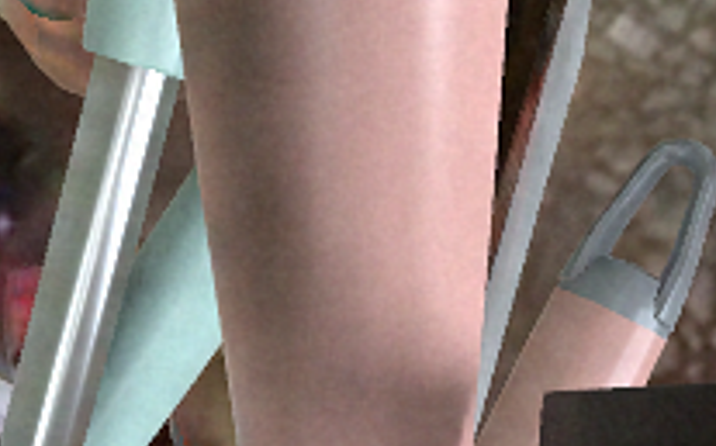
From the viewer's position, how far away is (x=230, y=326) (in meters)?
0.088

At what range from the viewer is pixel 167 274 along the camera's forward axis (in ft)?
0.645

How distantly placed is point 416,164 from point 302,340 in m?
0.019

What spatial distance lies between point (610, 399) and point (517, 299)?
0.363 metres

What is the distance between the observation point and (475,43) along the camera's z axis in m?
0.072

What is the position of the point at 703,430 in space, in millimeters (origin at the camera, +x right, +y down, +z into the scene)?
(18, 11, 49)

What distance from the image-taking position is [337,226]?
0.075m

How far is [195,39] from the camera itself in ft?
0.237

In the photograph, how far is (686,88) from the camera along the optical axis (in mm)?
430

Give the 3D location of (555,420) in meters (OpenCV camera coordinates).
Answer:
(0.017, 0.017, 0.083)

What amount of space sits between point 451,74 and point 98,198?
0.120m

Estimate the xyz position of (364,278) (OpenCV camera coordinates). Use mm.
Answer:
(1, 4, 77)

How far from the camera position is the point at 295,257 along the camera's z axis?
0.077m

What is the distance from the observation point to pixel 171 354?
198 mm

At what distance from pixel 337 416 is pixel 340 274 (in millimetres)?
16

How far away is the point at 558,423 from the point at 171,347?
5.09 inches

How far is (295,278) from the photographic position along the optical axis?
78 millimetres

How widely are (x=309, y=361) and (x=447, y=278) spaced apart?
0.014 meters
